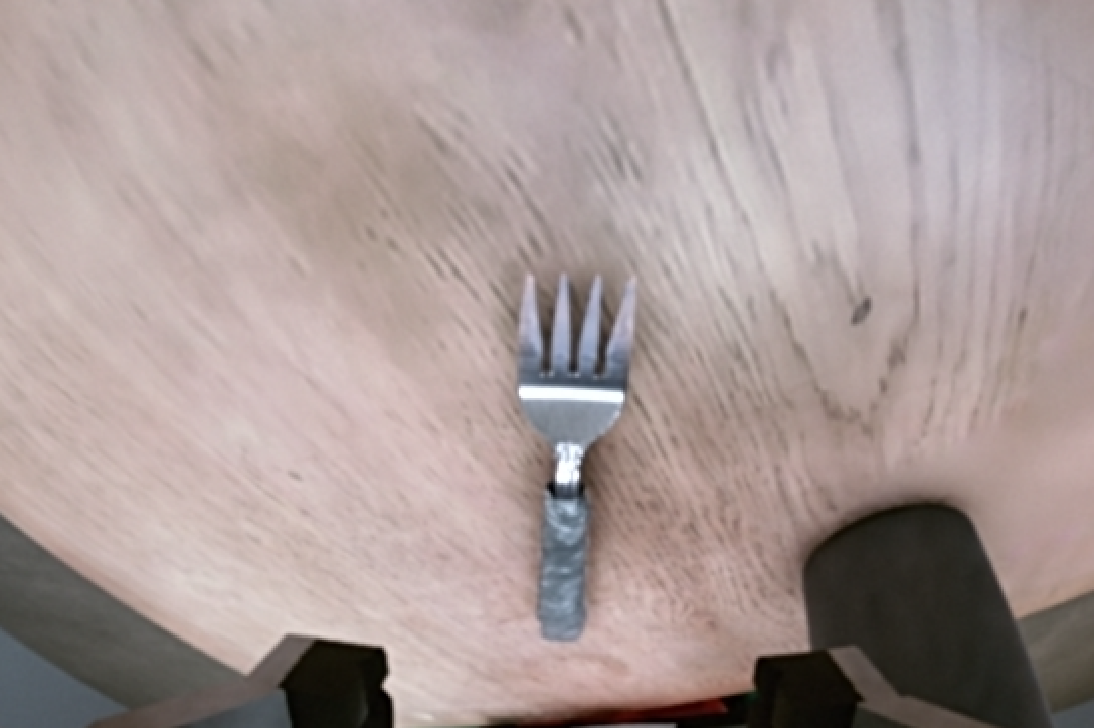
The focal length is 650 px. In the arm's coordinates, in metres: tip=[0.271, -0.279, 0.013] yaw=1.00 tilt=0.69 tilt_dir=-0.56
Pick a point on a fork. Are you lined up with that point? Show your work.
Fork: at (552, 405)
Going straight down, the gripper lands at: (577, 327)
Gap right in the picture ≈ -0.005 m
Gap up in the picture ≈ -0.022 m
Picture right, in the arm's axes = (cos(yaw), sin(yaw)) = (cos(1.00), sin(1.00)) = (0.540, 0.841)
Picture up, in the arm's axes = (-sin(yaw), cos(yaw)) = (-0.841, 0.540)
Move = gap right · picture right + gap up · picture up = -0.005 · (0.540, 0.841) + (-0.022) · (-0.841, 0.540) = (0.016, -0.016) m
Target = tip + move = (0.271, -0.279) + (0.016, -0.016) = (0.287, -0.295) m
Length of the move = √(0.016² + (-0.016)²) = 0.023 m
Lined up (within 0.02 m)? 0.023 ≥ 0.02, so no
